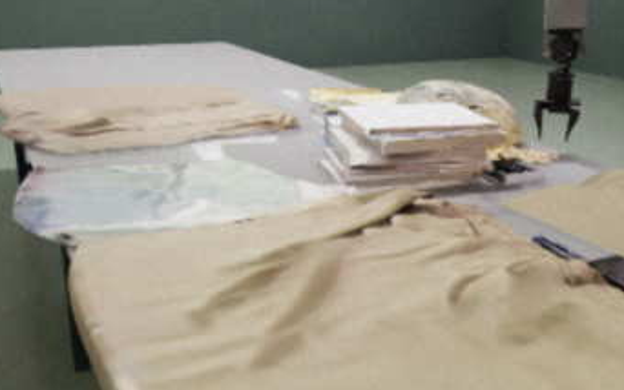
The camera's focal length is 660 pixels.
Prompt: What's the camera depth reading for the spot at (187, 336)?
Response: 764 mm

Prompt: what's the real distance the spot at (517, 197) to the spot at (502, 330)
Response: 538 mm

Prompt: Which of the spot at (617, 308) or the spot at (92, 236) is the shorter distance from the camera?
Response: The spot at (617, 308)

Prompt: Given the spot at (502, 330) and the spot at (37, 212), return the one closer to the camera.
Response: The spot at (502, 330)

Prompt: Can you tell me whether the spot at (278, 126) or the spot at (517, 197) is closer to the camera?
Response: The spot at (517, 197)

